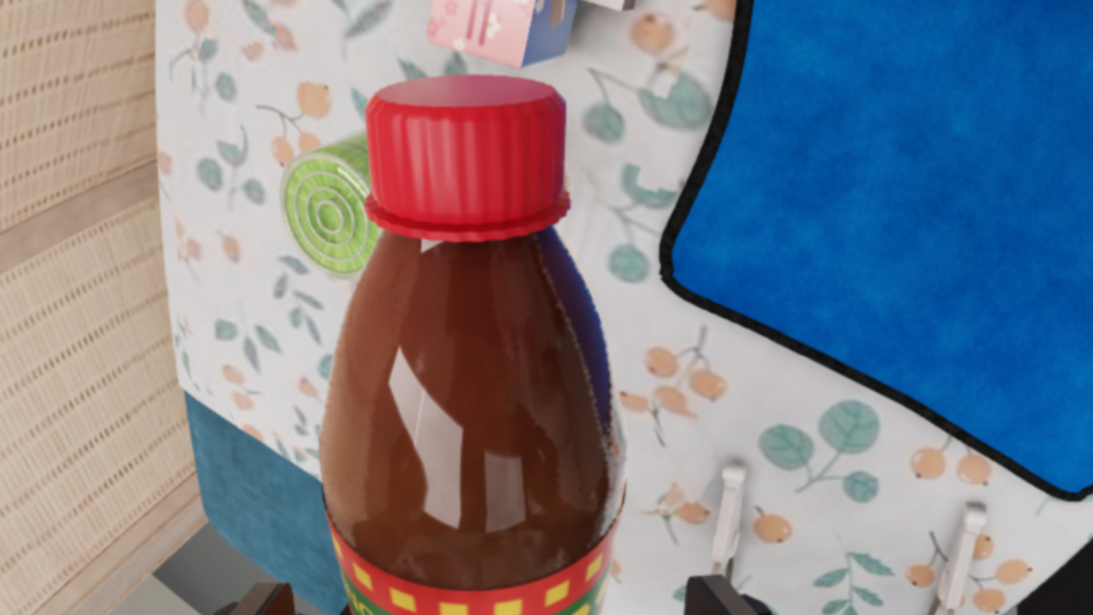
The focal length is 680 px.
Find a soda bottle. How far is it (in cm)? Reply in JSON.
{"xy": [518, 458], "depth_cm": 10.7}
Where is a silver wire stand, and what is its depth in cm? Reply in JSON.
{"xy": [953, 588], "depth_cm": 31.4}
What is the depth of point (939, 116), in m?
0.225
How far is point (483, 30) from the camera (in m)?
0.253
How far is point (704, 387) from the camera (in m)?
0.369
